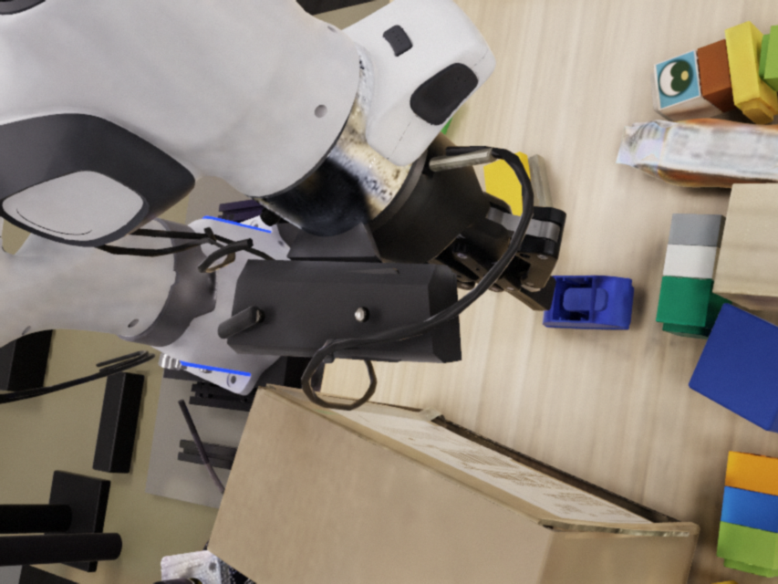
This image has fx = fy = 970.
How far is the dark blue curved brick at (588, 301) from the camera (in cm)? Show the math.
Actual span ≈ 3.7 cm
Opposite edges: (587, 329), (589, 275)
Span in pixels = √((589 - 587)² + (329 - 275)²) = 54 px
Distance from the camera = focal length × actual span / span in pixels = 970 × 3.7 / 54 = 66.5 cm
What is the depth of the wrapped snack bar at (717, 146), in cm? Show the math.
Actual span ≈ 4.1 cm
Opposite edges: (717, 118), (717, 187)
Span in pixels = 187 - 118 = 69 px
Distance from the camera = focal length × actual span / span in pixels = 970 × 4.1 / 69 = 57.6 cm
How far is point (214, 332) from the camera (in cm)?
91.4
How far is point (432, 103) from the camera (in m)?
0.437
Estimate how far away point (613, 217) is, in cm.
64.4
